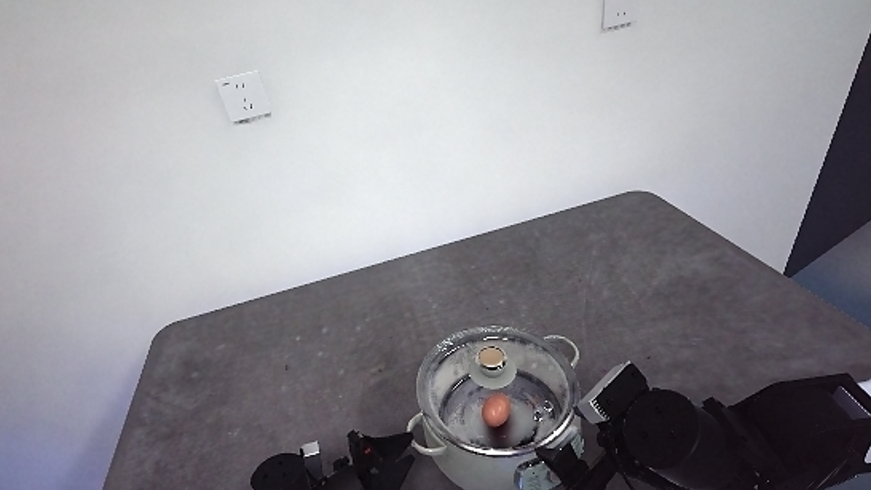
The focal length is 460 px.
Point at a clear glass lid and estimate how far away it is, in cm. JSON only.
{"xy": [488, 399], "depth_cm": 65.3}
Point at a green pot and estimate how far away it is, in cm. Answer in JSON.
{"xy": [506, 470], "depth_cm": 62.4}
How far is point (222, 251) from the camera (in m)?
1.126
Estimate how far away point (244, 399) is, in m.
0.940
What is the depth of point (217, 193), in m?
1.049
